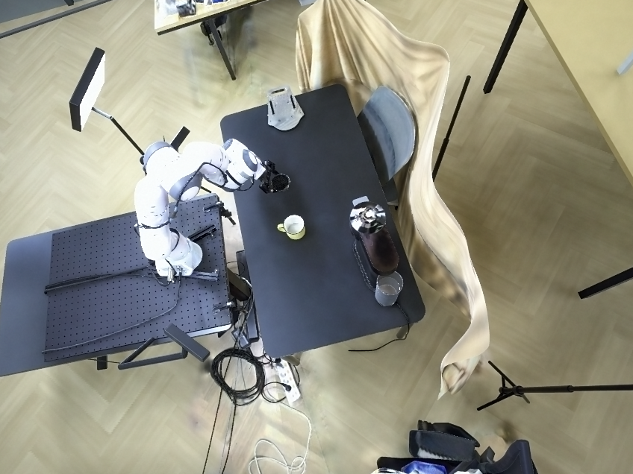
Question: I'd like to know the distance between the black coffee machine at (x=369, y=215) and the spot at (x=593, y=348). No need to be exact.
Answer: They're about 1.6 meters apart.

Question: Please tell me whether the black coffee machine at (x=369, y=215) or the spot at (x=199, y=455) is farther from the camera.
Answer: The spot at (x=199, y=455) is more distant.

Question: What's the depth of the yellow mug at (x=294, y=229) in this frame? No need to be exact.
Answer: The depth is 1.9 meters.

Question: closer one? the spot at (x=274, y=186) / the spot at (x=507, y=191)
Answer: That's the spot at (x=274, y=186).

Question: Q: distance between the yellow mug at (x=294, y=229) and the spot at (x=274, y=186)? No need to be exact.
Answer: 0.2 meters

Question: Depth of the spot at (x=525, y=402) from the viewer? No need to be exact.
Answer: The depth is 2.2 meters.

